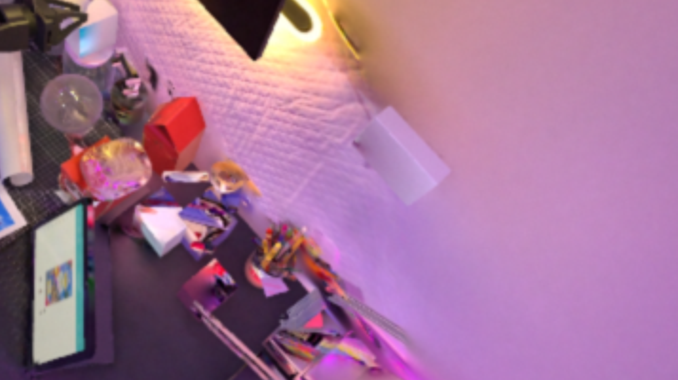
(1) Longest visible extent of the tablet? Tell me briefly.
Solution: 27.2 centimeters, roughly.
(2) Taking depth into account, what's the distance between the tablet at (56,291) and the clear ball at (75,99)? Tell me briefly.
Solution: Roughly 36.3 centimeters in a straight line.
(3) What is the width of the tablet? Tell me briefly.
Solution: Around 13.9 centimeters across.
